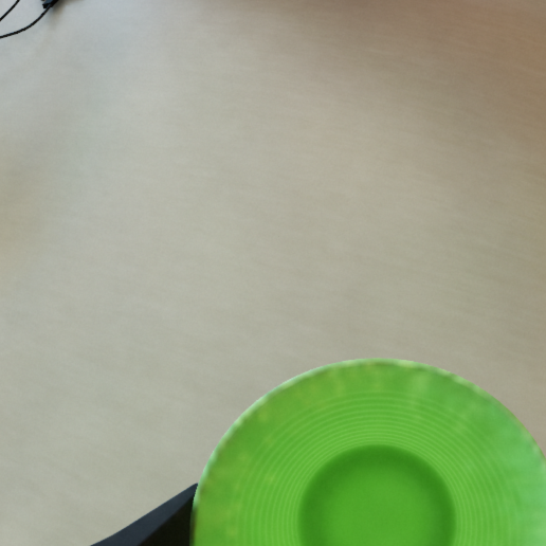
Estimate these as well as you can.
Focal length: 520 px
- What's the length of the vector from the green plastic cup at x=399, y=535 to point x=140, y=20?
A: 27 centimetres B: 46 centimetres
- B: 46 centimetres
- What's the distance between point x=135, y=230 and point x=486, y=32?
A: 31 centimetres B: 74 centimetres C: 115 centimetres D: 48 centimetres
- A: 31 centimetres
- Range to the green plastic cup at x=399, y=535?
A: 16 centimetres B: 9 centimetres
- A: 16 centimetres
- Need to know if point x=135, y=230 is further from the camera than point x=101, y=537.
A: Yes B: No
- A: Yes
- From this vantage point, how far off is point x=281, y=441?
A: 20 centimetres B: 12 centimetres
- B: 12 centimetres
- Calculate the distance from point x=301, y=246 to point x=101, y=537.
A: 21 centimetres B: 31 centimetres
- A: 21 centimetres
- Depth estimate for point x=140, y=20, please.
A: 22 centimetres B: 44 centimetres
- B: 44 centimetres
